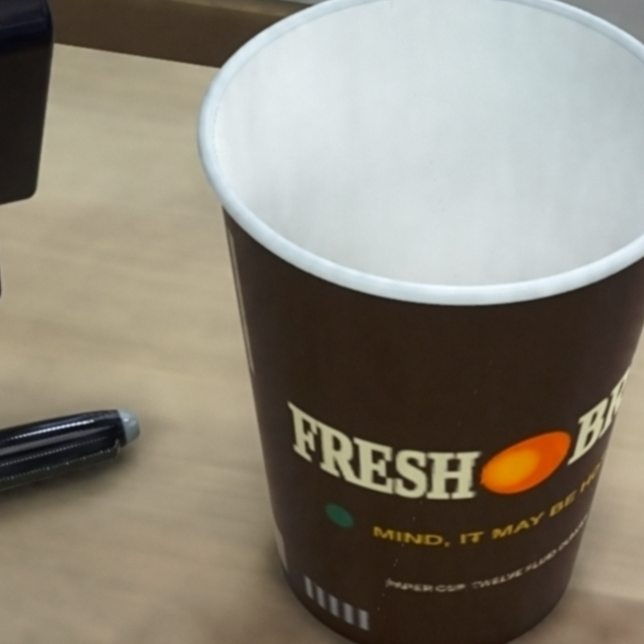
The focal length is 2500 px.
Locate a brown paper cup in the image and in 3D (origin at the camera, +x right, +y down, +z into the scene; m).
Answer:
(415, 458), at (0.017, 0.024, 0.442)

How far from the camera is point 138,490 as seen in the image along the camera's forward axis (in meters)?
0.522

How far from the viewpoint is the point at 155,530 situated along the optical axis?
51.3 cm

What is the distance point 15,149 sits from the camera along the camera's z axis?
405 millimetres

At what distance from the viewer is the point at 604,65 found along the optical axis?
18.28 inches

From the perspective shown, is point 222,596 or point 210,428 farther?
point 210,428

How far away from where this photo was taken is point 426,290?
0.407m

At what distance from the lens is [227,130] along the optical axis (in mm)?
451

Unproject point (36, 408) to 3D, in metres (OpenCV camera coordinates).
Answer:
(-0.061, 0.019, 0.539)

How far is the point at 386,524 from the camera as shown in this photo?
0.458m

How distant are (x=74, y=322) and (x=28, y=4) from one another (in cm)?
19.2

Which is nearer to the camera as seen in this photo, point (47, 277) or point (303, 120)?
point (303, 120)

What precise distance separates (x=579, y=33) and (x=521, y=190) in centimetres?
3.9

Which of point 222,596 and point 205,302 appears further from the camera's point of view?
point 205,302

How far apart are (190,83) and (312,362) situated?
20.5 cm

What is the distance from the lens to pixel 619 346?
0.440m

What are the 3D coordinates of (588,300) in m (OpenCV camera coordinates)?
(0.045, -0.004, 0.419)
